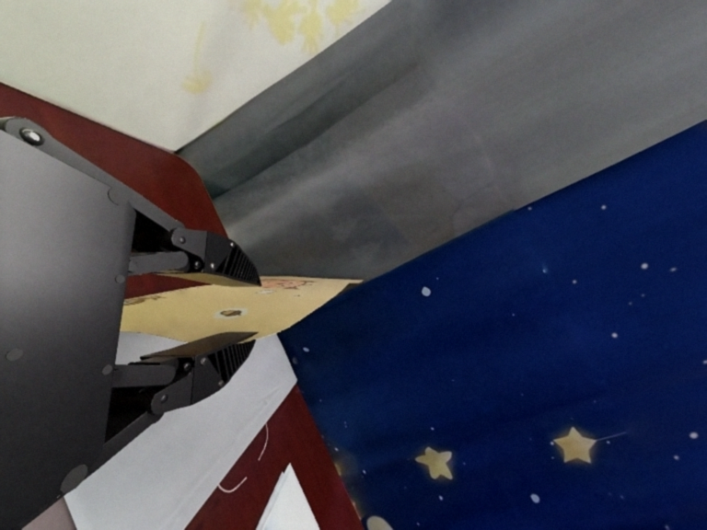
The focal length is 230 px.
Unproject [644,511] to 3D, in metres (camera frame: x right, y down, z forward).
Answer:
(0.489, 0.413, 0.382)

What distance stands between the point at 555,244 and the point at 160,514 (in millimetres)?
611

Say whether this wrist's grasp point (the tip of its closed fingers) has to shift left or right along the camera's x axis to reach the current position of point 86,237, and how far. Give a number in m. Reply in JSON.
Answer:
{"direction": "right", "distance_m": 0.016}

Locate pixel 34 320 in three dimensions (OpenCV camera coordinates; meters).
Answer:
(-0.068, 0.012, 0.048)

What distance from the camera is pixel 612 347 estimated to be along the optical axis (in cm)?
37.4

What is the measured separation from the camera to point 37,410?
48 mm

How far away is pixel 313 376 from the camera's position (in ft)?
1.580

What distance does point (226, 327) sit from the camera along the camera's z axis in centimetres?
18.1

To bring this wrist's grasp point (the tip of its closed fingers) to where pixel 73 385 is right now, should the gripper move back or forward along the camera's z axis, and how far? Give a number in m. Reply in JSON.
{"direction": "back", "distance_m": 0.119}

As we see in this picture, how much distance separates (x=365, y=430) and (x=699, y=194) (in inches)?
26.45

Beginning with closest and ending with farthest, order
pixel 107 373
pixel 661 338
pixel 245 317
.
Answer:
pixel 107 373 → pixel 245 317 → pixel 661 338

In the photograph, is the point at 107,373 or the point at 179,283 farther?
the point at 179,283

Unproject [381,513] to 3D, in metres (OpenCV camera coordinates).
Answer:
(0.059, 0.527, 0.482)

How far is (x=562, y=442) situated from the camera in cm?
40.5

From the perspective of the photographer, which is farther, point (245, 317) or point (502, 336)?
point (502, 336)

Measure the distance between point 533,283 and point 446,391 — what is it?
0.249 m

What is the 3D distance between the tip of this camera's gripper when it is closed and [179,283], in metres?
0.239

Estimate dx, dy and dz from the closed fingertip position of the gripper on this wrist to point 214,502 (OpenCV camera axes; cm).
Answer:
(-7.7, 24.3, 9.0)

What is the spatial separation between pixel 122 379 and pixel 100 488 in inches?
9.23

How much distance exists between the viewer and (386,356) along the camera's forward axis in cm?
44.9

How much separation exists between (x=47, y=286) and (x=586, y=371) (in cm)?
59.1

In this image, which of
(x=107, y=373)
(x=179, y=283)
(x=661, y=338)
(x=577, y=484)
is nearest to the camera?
(x=107, y=373)

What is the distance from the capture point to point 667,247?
1.152ft

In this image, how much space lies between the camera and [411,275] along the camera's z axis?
16.80 inches

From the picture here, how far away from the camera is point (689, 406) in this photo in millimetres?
365

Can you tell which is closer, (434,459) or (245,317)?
(245,317)

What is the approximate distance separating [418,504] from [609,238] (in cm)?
60.8
